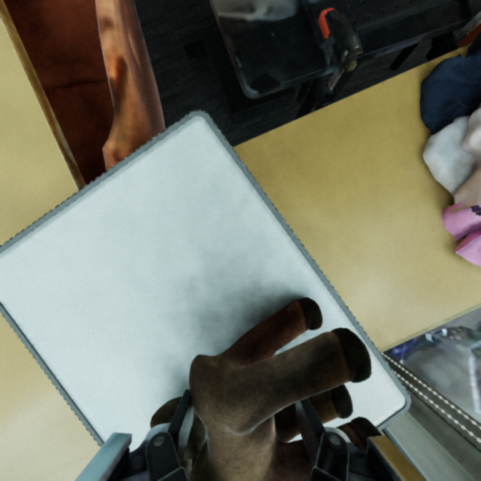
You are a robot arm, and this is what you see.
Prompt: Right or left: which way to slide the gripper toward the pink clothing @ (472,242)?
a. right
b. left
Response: a

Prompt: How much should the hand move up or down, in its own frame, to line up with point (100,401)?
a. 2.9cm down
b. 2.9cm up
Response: a

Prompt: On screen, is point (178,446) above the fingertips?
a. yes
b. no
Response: b

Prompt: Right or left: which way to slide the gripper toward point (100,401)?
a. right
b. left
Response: b

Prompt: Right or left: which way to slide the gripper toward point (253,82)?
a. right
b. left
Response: a

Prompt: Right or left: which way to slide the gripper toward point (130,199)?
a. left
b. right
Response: a

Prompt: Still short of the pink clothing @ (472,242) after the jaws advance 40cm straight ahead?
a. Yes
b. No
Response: b

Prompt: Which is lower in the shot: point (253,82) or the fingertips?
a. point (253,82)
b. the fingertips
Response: b

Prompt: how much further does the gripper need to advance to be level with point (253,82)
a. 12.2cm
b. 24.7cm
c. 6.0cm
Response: a

